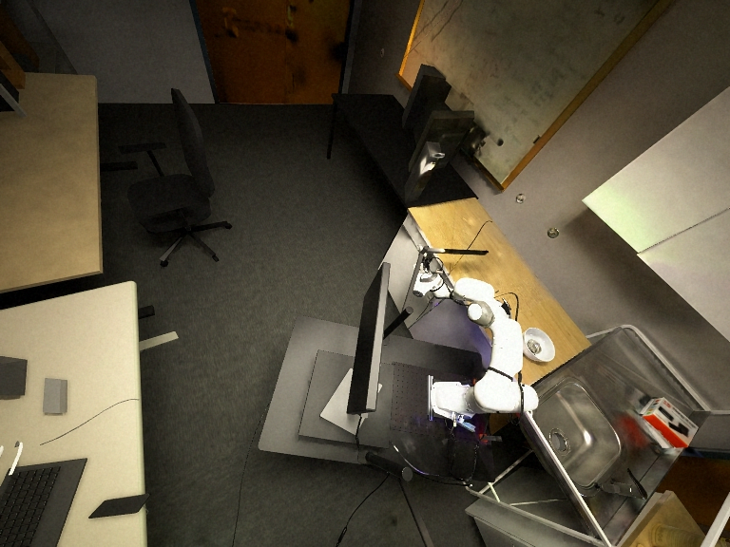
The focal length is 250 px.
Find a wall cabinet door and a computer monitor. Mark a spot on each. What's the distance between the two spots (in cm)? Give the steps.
Wall cabinet door: pixel (634, 209), depth ~ 123.2 cm
Computer monitor: pixel (359, 402), depth ~ 73.2 cm
Offset across the image ~ 151.5 cm
Depth offset = 123.2 - 73.2 = 50.0 cm
Straight-line distance = sqrt(offset across the image**2 + depth offset**2) = sqrt(151.5**2 + 50.0**2) = 159.5 cm
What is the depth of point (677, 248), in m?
1.144
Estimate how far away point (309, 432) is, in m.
1.005
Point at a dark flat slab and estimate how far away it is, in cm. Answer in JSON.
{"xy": [125, 502], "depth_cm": 87.0}
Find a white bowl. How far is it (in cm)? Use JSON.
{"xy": [547, 353], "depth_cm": 134.2}
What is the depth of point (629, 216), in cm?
125.4
